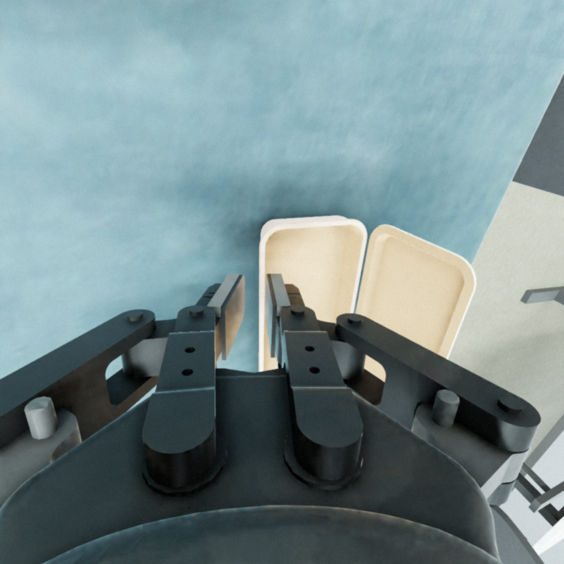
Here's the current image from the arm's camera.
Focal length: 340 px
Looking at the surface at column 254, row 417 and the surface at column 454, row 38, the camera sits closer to the surface at column 254, row 417.
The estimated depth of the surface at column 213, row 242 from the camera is 15.7 cm.
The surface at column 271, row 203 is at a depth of 15.9 cm.
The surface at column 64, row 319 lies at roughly 14.8 cm from the camera.
